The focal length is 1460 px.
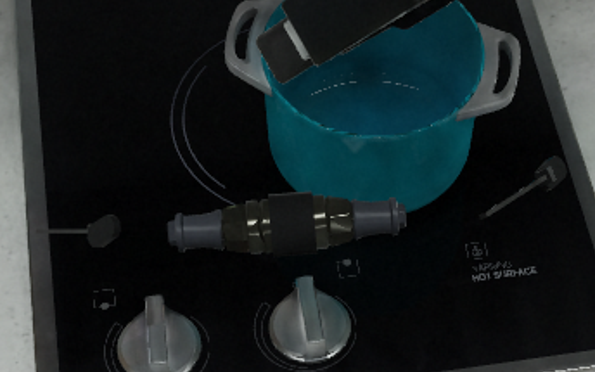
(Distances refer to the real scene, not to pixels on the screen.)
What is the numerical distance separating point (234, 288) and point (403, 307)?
3.44 inches

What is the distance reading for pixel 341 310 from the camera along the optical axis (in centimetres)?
73.9

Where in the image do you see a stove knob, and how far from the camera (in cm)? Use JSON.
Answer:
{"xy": [313, 324], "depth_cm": 71.6}

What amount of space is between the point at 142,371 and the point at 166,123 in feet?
0.526

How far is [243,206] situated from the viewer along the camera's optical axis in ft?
1.308

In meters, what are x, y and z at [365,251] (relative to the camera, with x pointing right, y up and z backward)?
(0.036, -0.034, -0.767)

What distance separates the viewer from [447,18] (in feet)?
2.549

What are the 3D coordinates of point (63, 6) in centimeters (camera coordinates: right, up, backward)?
(-13.5, 10.4, -87.4)

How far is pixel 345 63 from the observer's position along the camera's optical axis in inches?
32.58

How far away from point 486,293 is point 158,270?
6.67 inches

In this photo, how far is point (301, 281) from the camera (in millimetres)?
732

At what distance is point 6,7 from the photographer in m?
0.880

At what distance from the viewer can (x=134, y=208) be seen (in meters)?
0.785

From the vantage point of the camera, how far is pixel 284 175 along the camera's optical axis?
30.62 inches
